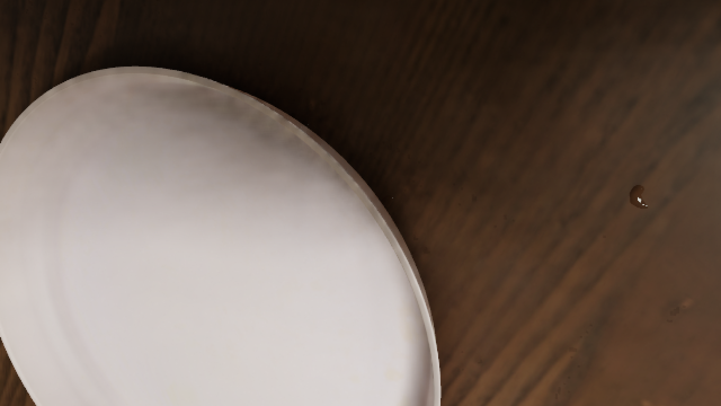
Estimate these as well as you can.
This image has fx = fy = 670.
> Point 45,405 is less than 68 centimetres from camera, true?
Yes
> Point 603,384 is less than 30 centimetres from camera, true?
Yes
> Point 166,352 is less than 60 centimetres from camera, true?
Yes
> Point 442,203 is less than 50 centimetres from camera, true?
Yes
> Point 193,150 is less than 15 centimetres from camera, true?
No
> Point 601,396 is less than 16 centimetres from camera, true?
No
